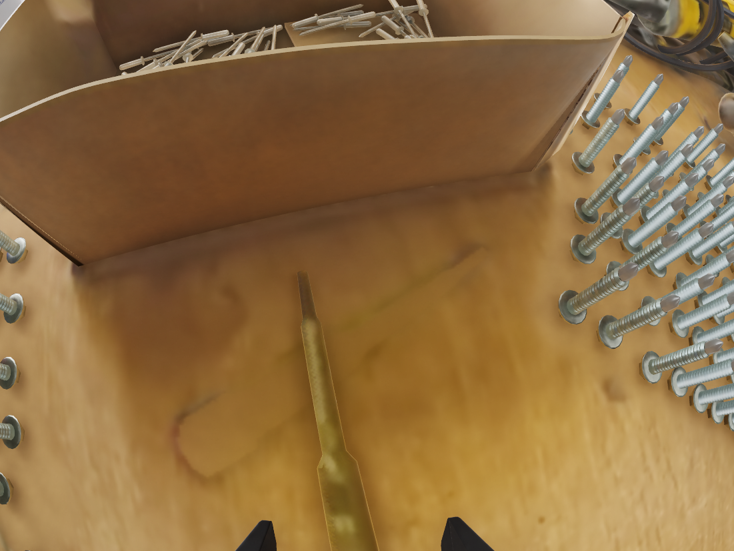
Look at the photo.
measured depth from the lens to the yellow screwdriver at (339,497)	9 centimetres
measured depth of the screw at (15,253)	12 centimetres
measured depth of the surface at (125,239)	12 centimetres
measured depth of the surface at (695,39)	20 centimetres
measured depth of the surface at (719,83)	26 centimetres
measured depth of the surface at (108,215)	10 centimetres
